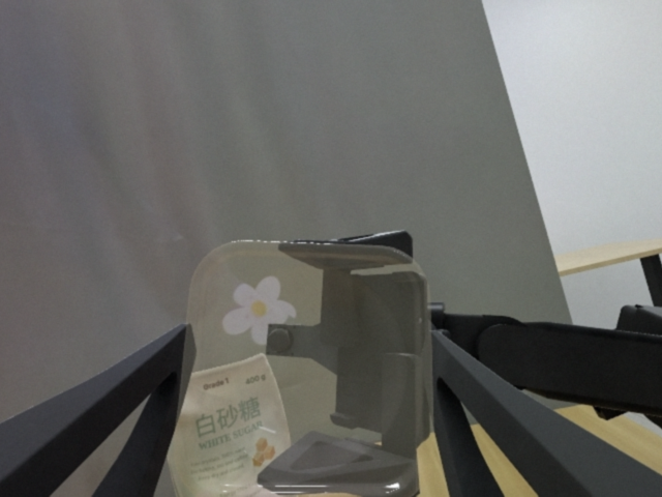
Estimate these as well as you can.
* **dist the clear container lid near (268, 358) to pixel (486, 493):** 0.073 m
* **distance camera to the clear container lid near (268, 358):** 0.113 m
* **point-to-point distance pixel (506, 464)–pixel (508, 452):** 0.421 m
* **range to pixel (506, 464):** 0.382 m
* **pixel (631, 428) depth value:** 0.397 m
